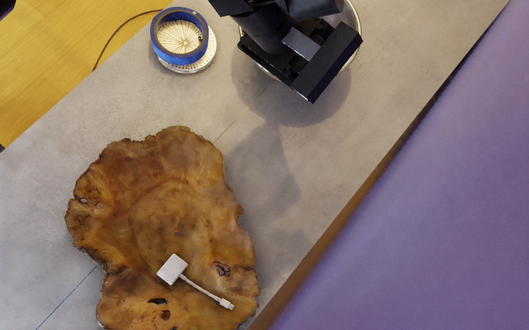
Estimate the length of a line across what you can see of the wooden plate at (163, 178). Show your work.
Real size ~ 20.7 cm
Edges: (91, 258), (238, 217)
Apparent size = sqrt((238 - 91)**2 + (258 - 217)**2) = 153 px
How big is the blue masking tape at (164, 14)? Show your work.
Real size ~ 9.7 cm
Edges: (179, 6), (179, 65)
Apparent size = 65 - 6 = 59 px
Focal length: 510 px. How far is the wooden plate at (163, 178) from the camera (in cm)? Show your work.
Distance = focal length * real size / apparent size = 510 * 20.7 / 153 = 69.0 cm
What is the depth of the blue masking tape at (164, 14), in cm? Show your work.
Distance = focal length * real size / apparent size = 510 * 9.7 / 59 = 83.8 cm
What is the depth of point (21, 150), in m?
0.757
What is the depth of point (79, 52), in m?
1.639
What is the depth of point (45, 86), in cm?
158.8
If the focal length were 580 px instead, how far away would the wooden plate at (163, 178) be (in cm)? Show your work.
Distance = focal length * real size / apparent size = 580 * 20.7 / 153 = 78.5 cm
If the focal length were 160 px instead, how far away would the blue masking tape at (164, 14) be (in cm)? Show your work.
Distance = focal length * real size / apparent size = 160 * 9.7 / 59 = 26.3 cm
